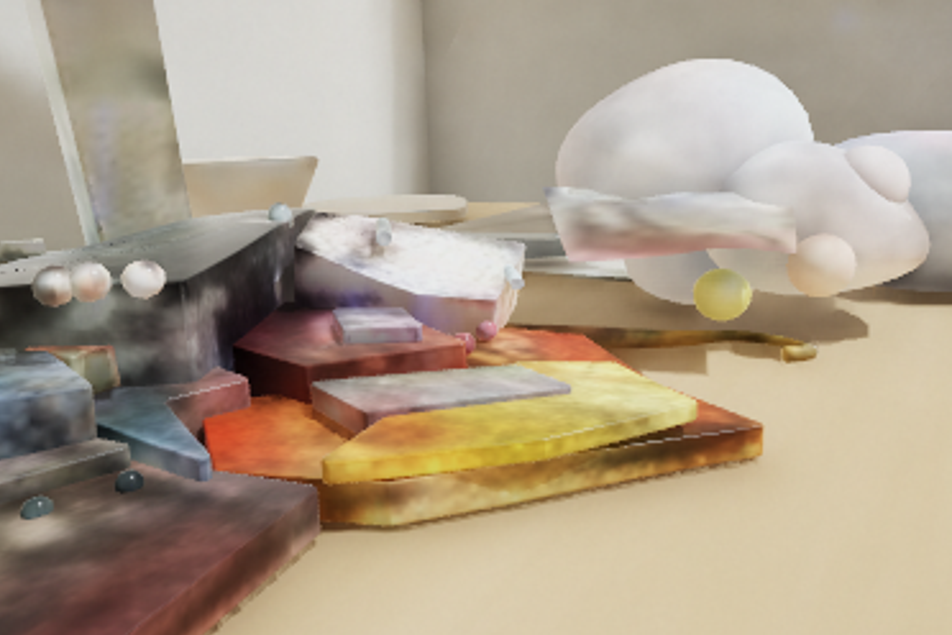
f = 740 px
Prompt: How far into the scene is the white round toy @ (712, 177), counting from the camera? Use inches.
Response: 6.0

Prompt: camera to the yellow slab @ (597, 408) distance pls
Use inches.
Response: 3.8

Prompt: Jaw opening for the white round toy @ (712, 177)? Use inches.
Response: 2.8

